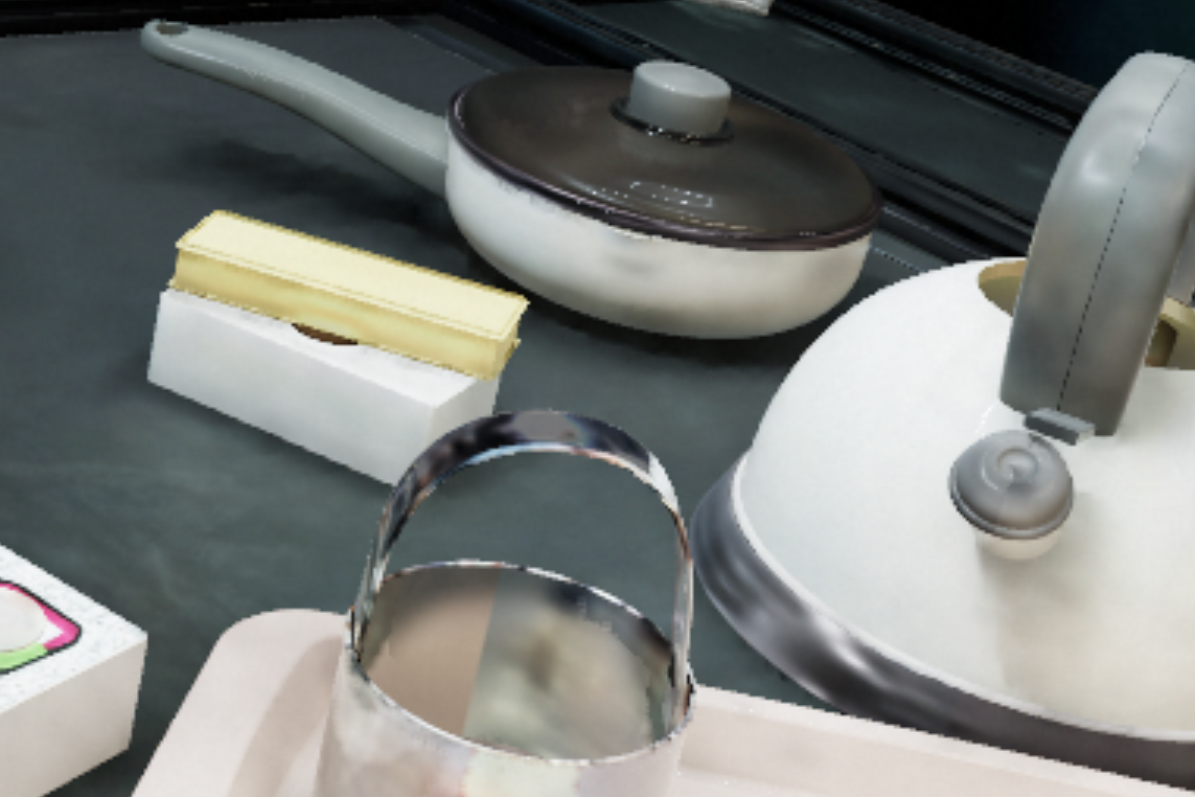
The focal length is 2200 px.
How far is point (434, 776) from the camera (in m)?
0.320
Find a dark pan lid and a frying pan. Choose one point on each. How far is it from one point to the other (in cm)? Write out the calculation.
Dark pan lid: at (632, 123), depth ≈ 58.2 cm
Frying pan: at (406, 139), depth ≈ 59.6 cm
Gap in the image plane ≈ 6.0 cm
Depth gap = 59.6 − 58.2 = 1.4 cm
Straight-line distance = √(gap in the image plane² + depth gap²) = √(6.0² + 1.4²) = 6.2 cm
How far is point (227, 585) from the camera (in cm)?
41.6
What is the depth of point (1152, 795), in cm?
38.3
